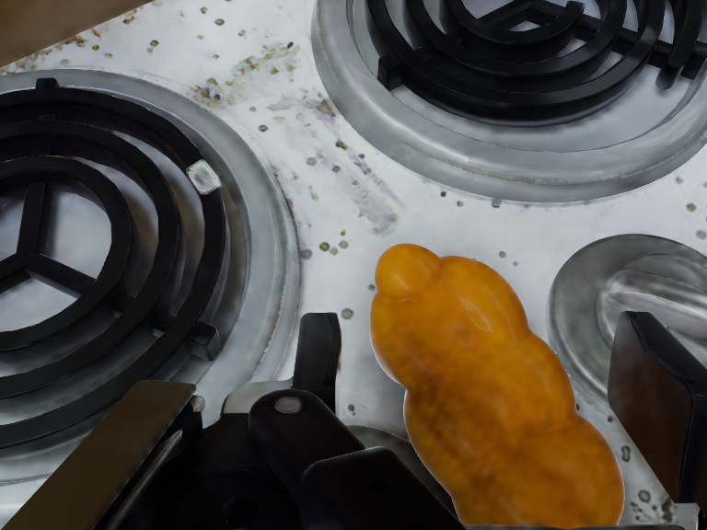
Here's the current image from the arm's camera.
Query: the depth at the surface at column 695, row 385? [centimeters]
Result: 13.1
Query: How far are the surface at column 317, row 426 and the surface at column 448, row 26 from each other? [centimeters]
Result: 16.1
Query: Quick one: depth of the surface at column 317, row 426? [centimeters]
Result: 11.3
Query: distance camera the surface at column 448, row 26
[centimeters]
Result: 23.8
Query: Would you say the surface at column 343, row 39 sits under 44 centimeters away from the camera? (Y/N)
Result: Y
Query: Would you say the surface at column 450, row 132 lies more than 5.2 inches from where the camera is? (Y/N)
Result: Y
